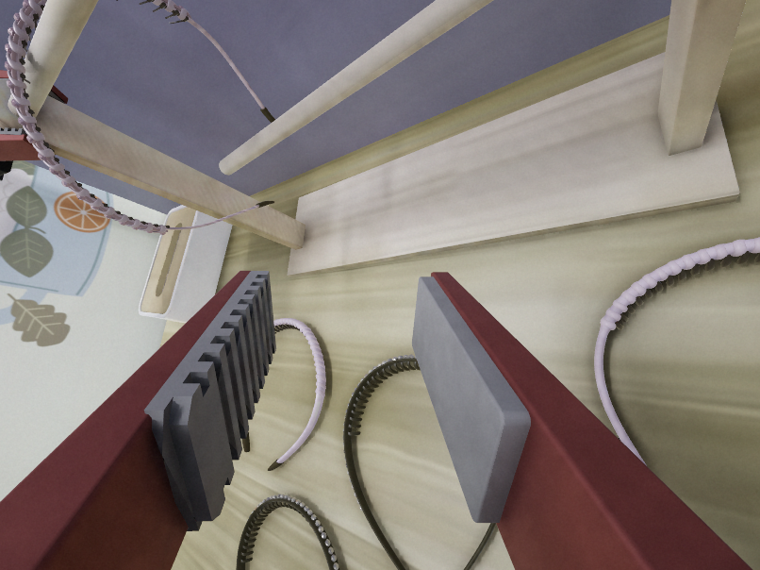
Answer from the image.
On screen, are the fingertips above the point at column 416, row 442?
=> yes
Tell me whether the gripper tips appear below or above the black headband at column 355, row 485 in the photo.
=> above
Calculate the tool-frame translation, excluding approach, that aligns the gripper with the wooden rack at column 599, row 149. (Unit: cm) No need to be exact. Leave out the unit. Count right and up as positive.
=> (16, 3)
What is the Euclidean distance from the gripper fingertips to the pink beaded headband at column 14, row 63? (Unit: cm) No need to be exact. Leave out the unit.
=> 19
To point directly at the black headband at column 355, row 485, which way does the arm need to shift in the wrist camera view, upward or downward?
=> down
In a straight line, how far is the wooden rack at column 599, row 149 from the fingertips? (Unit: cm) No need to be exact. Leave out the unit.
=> 22
